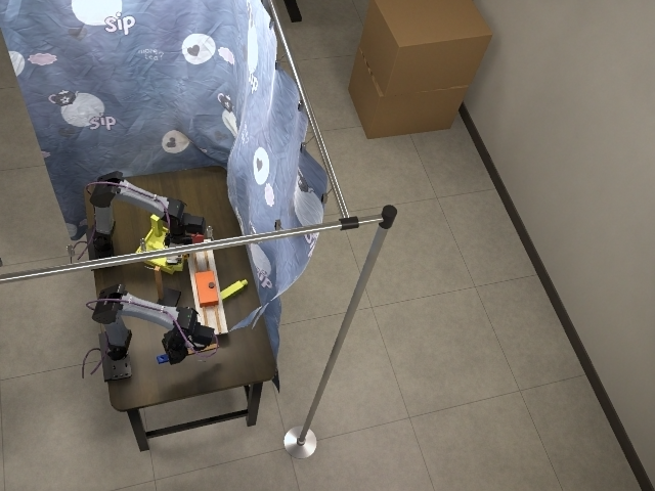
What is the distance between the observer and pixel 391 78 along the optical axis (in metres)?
3.718

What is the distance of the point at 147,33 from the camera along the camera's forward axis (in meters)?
2.305

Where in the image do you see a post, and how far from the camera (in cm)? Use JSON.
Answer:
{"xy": [163, 300], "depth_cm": 258.4}

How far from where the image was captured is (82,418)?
3060 millimetres

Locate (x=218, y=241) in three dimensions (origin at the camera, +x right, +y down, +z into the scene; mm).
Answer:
(-233, -8, 1463)

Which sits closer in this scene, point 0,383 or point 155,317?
point 155,317

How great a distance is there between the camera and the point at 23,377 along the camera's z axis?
10.229 feet

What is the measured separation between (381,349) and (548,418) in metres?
0.886

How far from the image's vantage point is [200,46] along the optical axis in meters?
2.388

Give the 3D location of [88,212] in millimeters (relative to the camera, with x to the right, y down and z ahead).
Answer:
(-966, -134, 2766)

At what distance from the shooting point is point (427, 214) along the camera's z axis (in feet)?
12.892

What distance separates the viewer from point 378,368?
11.114ft

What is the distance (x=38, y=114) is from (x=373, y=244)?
4.856 ft

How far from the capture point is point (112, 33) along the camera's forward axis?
225.7 centimetres

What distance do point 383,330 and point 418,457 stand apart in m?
0.650

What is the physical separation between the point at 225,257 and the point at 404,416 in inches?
48.01

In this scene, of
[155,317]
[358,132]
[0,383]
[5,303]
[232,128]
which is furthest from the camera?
[358,132]

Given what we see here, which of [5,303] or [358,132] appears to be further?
[358,132]
